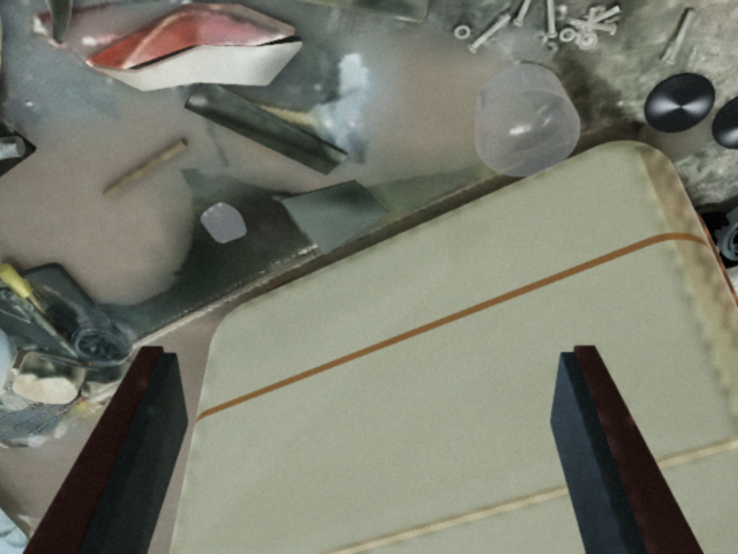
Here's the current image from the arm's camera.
Question: Please estimate how far the clear plastic container @ [505, 135] lies from the black round cap @ [674, 99]. Roughly is fine. Spell it out.
Answer: eleven centimetres

Question: Range to the black round cap @ [674, 99]? Roughly is fine. Spell it out.
Answer: fifty-one centimetres

Question: Could you check if the point at [590, 23] is closer to the camera than 30 centimetres?
Answer: nope

Question: Along the viewing direction, how far away is the clear plastic container @ [505, 135]? Roughly is fine. Spell it out.
Answer: fifty-four centimetres

Question: Checking: how far is the point at [427, 456] from my camera right now? Roughly is fine. Spell it out.
Answer: forty-four centimetres

Question: I'd like to know which is nearer the camera: the point at [54, 343] or the point at [637, 314].
Answer: the point at [637, 314]

